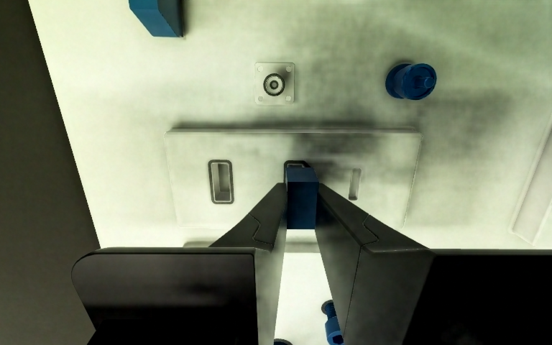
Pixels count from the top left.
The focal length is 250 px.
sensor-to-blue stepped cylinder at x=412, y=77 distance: 10 centimetres.
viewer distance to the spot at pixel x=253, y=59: 11 centimetres.
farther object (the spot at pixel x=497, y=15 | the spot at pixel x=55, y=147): The spot at pixel x=55, y=147.
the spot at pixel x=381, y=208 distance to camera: 13 centimetres.
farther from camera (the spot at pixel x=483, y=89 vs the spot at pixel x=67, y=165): The spot at pixel x=67, y=165.
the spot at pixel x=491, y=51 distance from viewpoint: 11 centimetres.
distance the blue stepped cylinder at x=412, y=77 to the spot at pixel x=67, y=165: 17 centimetres.
